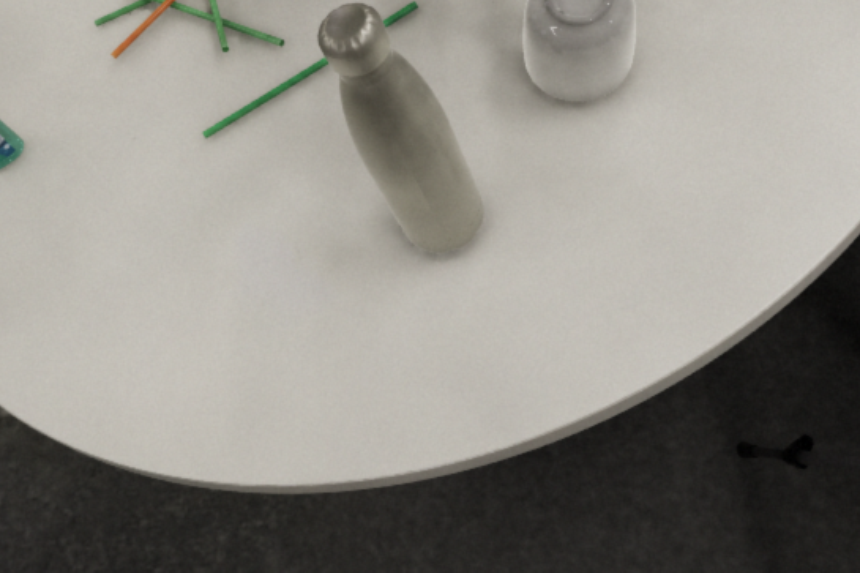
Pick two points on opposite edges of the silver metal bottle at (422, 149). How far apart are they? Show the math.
Physical size: about 6.7 cm
Edge pixels: (371, 175), (454, 133)
Apparent size = sqrt((454 - 371)^2 + (175 - 133)^2) = 93 px
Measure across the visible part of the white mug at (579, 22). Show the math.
Physical size: about 8.5 cm
Edge pixels: (524, 22), (635, 24)
Apparent size = sqrt((635 - 524)^2 + (24 - 22)^2) = 111 px
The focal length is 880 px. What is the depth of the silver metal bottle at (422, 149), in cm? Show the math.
Depth = focal length * physical size / apparent size = 880 * 6.7 / 93 = 63.4 cm
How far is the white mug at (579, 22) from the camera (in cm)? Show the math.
Depth = focal length * physical size / apparent size = 880 * 8.5 / 111 = 67.4 cm
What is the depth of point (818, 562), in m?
1.144
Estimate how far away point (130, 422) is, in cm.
75.3
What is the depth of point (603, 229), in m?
0.689
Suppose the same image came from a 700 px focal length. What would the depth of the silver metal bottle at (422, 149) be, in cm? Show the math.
Depth = focal length * physical size / apparent size = 700 * 6.7 / 93 = 50.4 cm
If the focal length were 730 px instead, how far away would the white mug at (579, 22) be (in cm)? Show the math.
Depth = focal length * physical size / apparent size = 730 * 8.5 / 111 = 55.9 cm
